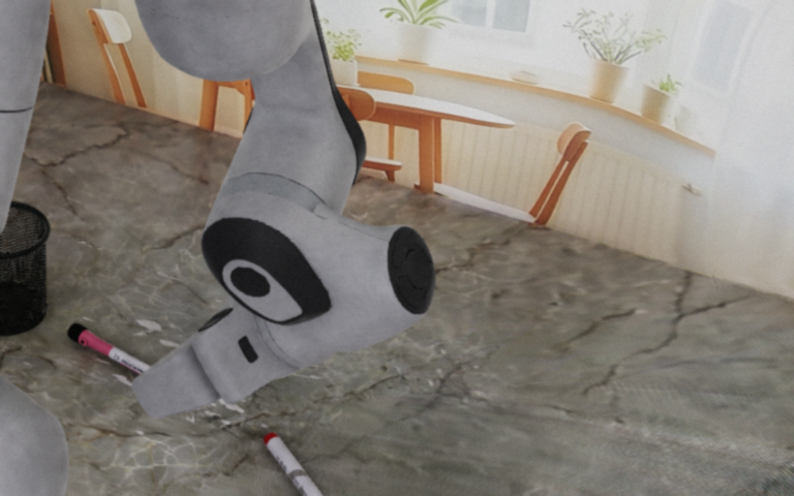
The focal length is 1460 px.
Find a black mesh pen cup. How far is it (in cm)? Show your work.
Pixel: (19, 297)
Endpoints: (25, 203), (25, 331)
Span in the image = 331 − 203 = 128 px
Actual span ≈ 12.2 cm
Distance = focal length × actual span / span in the image = 1460 × 12.2 / 128 = 139.2 cm
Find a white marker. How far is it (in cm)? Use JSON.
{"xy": [308, 485], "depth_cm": 125.3}
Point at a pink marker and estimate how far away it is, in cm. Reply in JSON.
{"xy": [133, 362], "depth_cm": 135.8}
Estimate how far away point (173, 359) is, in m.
1.17
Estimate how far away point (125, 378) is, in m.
1.36
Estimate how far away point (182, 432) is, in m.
1.31
